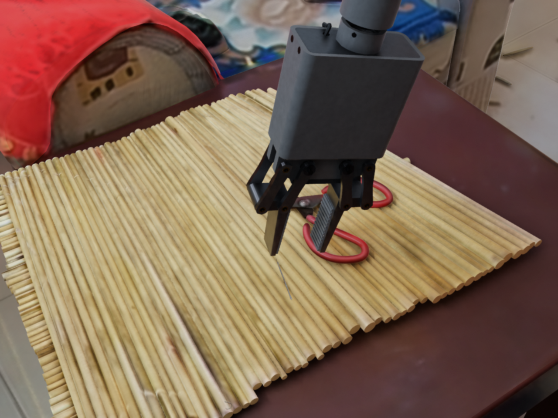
* **the red handled scissors seen at (x=339, y=259)–point (x=193, y=183) distance:** 21.6 centimeters
* **the red handled scissors seen at (x=339, y=259) observed depth:** 72.1 centimeters
* **real distance point (x=70, y=403) to point (x=207, y=179):** 31.6 centimeters
* **point (x=401, y=40) distance from viewpoint:** 51.3 centimeters
* **range point (x=401, y=40) to point (x=118, y=402):** 40.3 centimeters
* **range point (x=82, y=203) to point (x=550, y=331):** 53.9 centimeters
* **point (x=82, y=203) distance from viewpoint:** 79.4 centimeters
